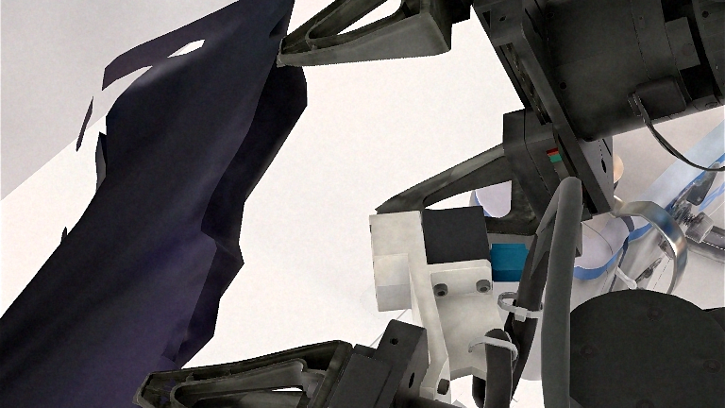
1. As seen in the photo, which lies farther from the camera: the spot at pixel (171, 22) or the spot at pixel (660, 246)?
the spot at pixel (171, 22)
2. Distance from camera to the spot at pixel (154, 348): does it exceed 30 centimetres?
yep
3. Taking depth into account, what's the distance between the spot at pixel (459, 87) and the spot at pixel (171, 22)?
29.2 centimetres
